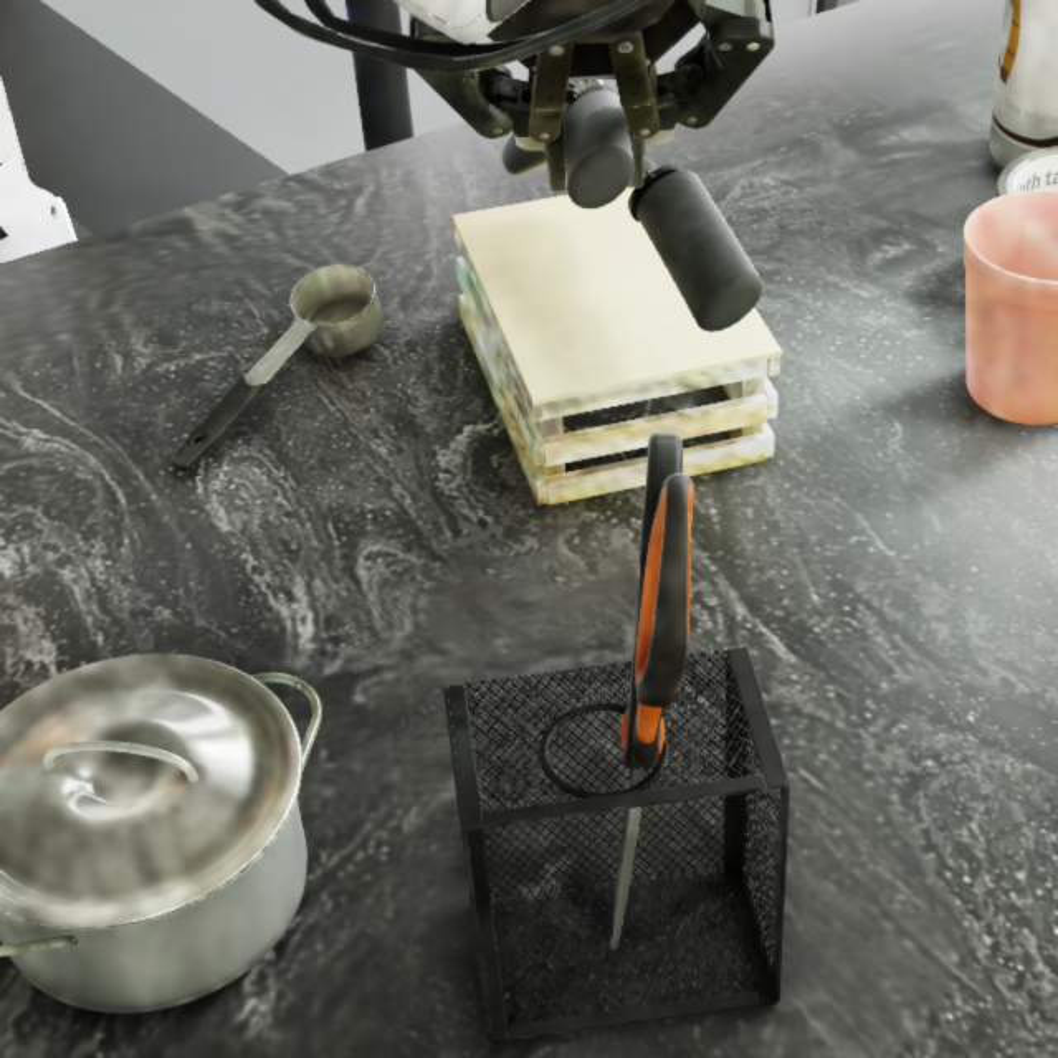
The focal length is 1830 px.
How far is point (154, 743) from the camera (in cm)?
62.6
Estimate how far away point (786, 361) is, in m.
0.873
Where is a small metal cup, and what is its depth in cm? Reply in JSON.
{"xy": [318, 308], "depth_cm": 91.7}
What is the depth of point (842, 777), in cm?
67.4
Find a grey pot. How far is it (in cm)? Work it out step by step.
Position in the image: (88, 966)
Opposite edges: (29, 980), (305, 877)
Span in the image = sqrt((305 - 29)^2 + (980 - 877)^2) = 295 px
Actual span ≈ 9.7 cm
Distance = focal length * actual span / span in the image = 1830 * 9.7 / 295 = 60.2 cm
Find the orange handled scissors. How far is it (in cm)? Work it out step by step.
Position in the image: (642, 719)
Opposite edges: (646, 770), (678, 436)
Span in the image = sqrt((678 - 646)^2 + (770 - 436)^2) = 336 px
Actual span ≈ 10.0 cm
Distance = focal length * actual span / span in the image = 1830 * 10.0 / 336 = 54.5 cm
